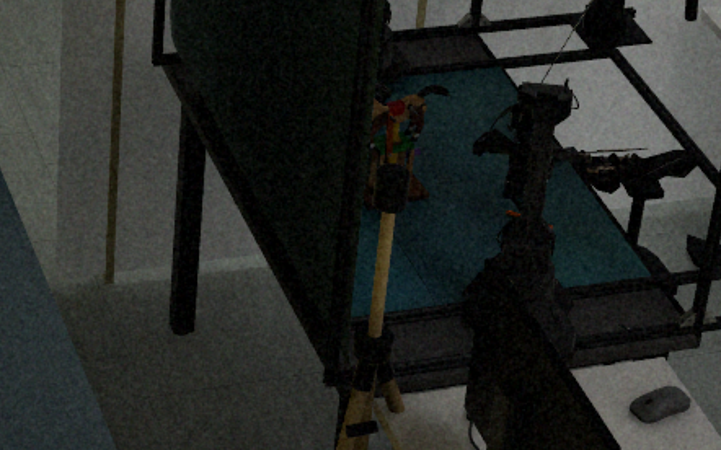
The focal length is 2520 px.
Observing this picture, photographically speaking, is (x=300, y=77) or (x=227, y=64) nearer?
(x=300, y=77)

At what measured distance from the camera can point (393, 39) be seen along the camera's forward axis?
578.9 cm

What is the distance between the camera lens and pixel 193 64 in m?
5.461

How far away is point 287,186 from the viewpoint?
4.906 metres

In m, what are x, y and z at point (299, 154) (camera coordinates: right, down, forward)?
(-0.117, -0.136, 4.812)

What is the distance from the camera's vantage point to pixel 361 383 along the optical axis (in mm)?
4547

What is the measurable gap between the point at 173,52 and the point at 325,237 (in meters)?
1.055

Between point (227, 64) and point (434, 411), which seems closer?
point (434, 411)

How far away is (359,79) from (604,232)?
105.0 cm

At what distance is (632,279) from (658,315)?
0.336ft

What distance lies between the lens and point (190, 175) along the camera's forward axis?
5.740 m

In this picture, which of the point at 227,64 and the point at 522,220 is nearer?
the point at 522,220

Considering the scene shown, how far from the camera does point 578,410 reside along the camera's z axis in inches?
161.37

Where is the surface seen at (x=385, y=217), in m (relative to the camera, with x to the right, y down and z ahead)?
(0.044, -0.013, 4.377)

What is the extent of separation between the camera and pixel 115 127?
589.8 cm

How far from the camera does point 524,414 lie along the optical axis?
4321mm

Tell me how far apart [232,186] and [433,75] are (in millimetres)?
658
